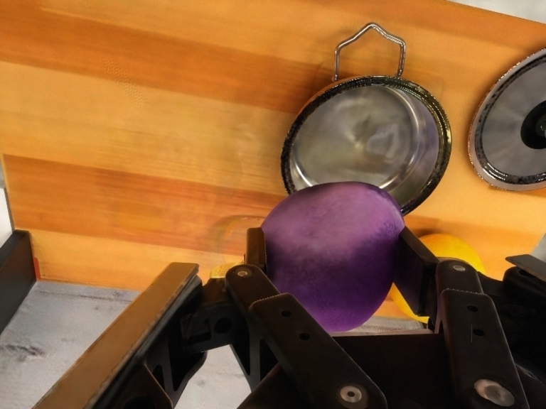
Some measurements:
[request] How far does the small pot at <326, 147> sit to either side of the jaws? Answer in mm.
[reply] right: 16 mm
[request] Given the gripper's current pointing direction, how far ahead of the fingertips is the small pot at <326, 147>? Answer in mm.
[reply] 94 mm
